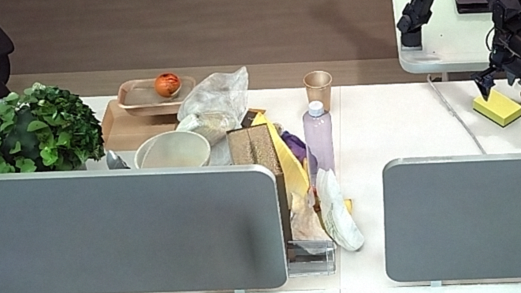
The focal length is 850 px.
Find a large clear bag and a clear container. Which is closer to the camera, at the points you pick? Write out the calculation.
Large clear bag: pixel (222, 99), depth ≈ 202.0 cm
Clear container: pixel (309, 262), depth ≈ 175.0 cm
Depths: 175.0 < 202.0
Closer: clear container
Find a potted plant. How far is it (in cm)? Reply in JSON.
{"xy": [43, 122], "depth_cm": 182.1}
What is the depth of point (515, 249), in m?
1.69
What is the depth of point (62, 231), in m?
1.65
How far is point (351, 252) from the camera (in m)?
1.84
